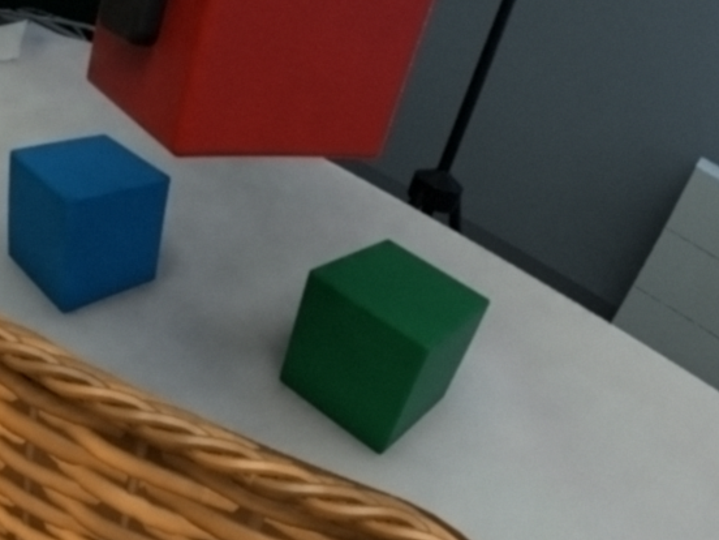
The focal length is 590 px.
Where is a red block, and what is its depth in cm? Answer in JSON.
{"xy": [250, 48], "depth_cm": 8.7}
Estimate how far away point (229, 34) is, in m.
0.082
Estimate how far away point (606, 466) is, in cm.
23.6
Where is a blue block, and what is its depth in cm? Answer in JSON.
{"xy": [94, 234], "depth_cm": 19.6}
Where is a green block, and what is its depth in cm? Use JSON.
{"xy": [390, 316], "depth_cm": 18.4}
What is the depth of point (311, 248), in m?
0.312
